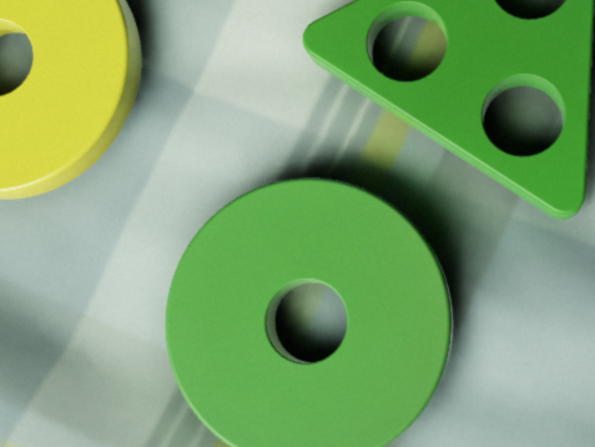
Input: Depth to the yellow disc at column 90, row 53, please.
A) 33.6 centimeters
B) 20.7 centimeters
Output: B) 20.7 centimeters
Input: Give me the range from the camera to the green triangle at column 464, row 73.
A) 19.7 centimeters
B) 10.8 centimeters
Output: A) 19.7 centimeters
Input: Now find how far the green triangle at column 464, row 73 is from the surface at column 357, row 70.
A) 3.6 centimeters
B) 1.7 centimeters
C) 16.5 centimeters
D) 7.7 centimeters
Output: B) 1.7 centimeters
